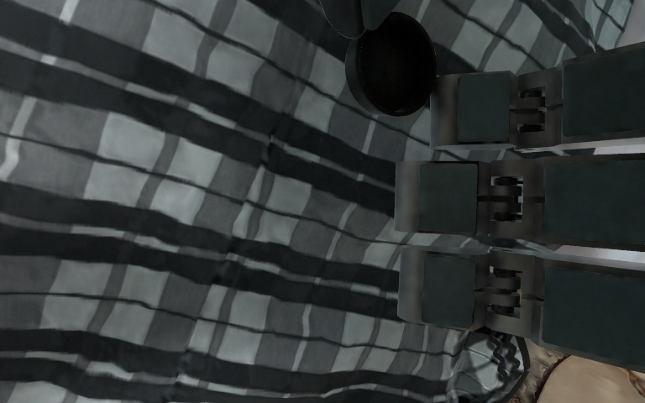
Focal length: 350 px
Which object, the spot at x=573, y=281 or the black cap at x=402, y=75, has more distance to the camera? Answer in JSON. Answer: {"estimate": "black cap at x=402, y=75"}
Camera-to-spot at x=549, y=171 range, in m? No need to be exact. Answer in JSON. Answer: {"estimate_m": 0.10}
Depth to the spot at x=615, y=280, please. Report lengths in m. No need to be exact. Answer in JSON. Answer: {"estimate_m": 0.09}
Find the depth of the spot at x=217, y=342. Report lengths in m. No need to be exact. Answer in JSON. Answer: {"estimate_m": 0.17}
